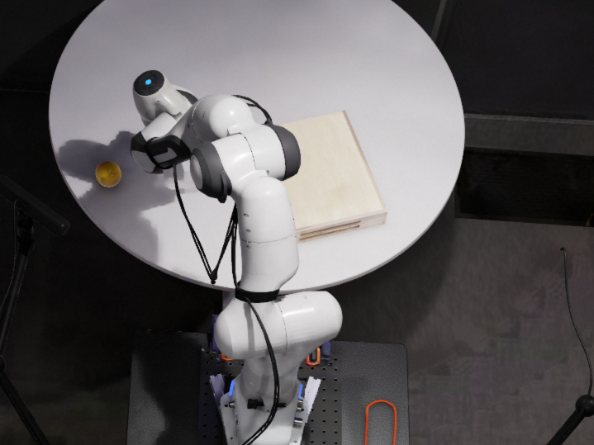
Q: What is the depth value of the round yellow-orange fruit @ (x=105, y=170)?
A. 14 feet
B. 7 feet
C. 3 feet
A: A. 14 feet
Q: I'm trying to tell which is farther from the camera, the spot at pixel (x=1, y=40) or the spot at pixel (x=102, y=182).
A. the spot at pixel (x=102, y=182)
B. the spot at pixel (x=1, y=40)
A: B. the spot at pixel (x=1, y=40)
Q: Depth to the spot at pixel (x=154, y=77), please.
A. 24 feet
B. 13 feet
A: B. 13 feet
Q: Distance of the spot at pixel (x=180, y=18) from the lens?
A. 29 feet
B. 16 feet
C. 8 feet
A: B. 16 feet
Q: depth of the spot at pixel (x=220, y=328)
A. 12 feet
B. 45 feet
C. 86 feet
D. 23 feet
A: A. 12 feet
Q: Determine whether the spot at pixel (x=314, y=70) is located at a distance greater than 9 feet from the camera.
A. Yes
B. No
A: A. Yes
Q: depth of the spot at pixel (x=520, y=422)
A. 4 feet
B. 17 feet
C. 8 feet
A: B. 17 feet
